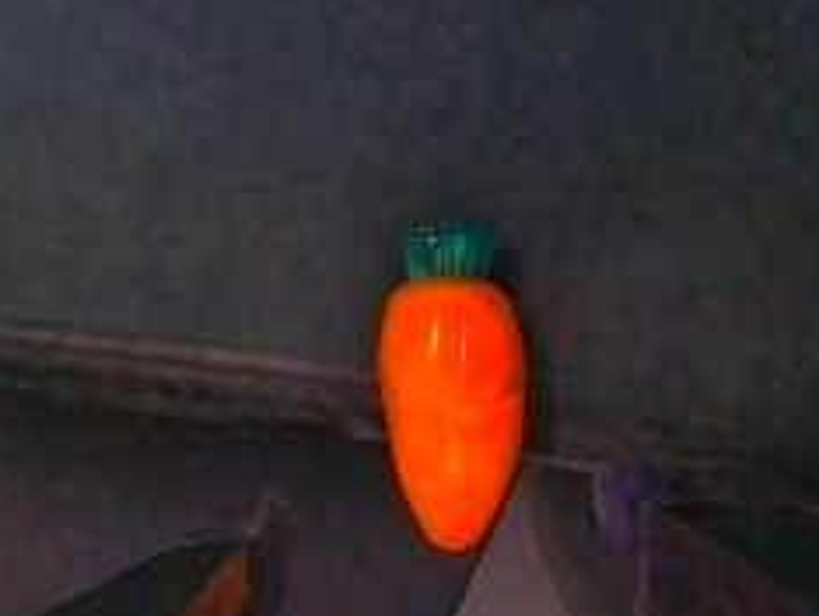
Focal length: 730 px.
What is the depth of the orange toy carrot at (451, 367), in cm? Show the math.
Real size ≈ 8.3 cm
Opposite edges: (451, 224), (451, 548)
Size in the image = 548 - 224 = 324 px
Depth = focal length * real size / size in the image = 730 * 8.3 / 324 = 18.7 cm
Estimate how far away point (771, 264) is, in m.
0.204
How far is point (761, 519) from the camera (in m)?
0.106
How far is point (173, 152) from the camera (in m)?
0.188
